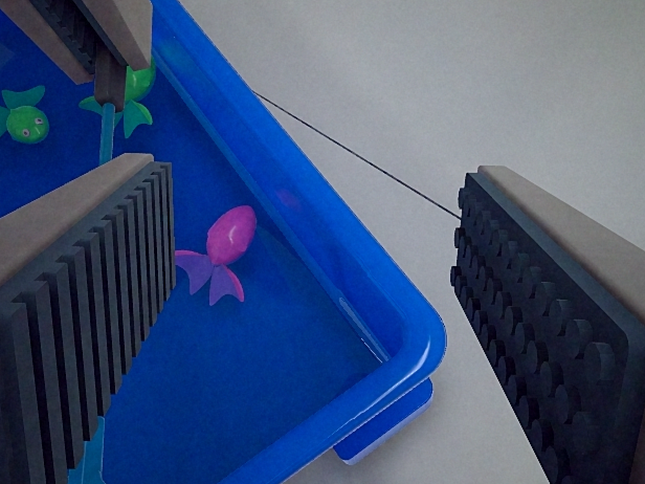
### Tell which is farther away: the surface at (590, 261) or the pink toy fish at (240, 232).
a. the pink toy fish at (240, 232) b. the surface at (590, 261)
a

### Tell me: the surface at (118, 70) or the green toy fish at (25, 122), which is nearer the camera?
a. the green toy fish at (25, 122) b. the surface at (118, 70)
b

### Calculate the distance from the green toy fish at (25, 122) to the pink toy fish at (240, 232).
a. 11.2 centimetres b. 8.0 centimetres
a

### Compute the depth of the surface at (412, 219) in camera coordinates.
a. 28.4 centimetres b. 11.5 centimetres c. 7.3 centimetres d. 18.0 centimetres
a

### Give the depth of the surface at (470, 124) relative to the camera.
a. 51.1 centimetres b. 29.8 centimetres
b

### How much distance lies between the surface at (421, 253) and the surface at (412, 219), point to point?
1.6 centimetres

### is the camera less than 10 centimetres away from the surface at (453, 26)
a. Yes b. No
b

